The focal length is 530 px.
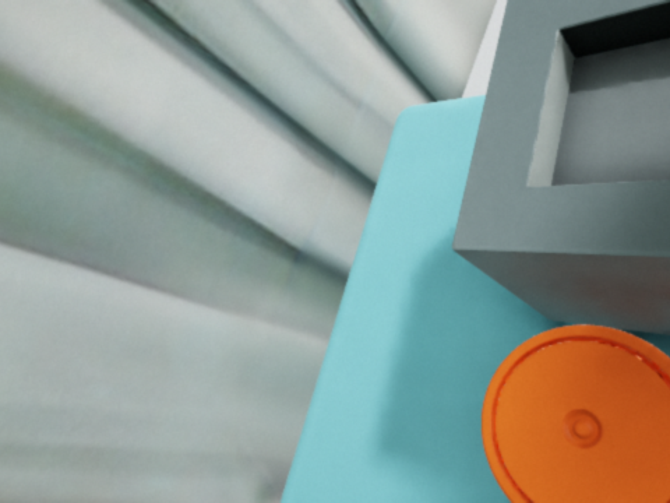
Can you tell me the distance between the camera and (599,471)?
0.368 ft

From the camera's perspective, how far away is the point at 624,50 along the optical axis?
0.531 ft

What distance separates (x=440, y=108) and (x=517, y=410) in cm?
20.0

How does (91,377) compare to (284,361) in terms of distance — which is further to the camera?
(284,361)

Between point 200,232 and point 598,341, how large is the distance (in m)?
0.223

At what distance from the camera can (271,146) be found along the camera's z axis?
31.4cm

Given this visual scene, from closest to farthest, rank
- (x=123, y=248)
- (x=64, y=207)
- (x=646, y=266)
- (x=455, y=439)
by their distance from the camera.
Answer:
1. (x=646, y=266)
2. (x=455, y=439)
3. (x=64, y=207)
4. (x=123, y=248)

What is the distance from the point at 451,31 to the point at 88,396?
0.359 metres

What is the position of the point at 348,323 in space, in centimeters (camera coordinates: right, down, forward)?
(0.7, 3.7, 27.7)

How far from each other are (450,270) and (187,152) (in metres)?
0.147

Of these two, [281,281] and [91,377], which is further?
[281,281]

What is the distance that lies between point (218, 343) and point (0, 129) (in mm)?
157

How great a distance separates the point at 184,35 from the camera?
0.894 feet

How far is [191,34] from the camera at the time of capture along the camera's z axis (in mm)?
273

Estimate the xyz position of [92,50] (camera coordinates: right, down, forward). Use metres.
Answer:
(-0.110, -0.091, 0.236)

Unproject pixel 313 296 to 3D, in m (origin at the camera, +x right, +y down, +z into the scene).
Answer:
(-0.015, 0.031, 0.366)

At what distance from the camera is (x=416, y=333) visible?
24.9 centimetres

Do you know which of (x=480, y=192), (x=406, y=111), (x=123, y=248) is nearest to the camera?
(x=480, y=192)

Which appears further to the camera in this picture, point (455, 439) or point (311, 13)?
point (311, 13)

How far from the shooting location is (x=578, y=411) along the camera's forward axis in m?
0.119

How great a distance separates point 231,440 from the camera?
0.329m

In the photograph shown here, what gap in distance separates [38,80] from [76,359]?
130 millimetres

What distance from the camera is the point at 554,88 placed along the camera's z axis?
16.1cm
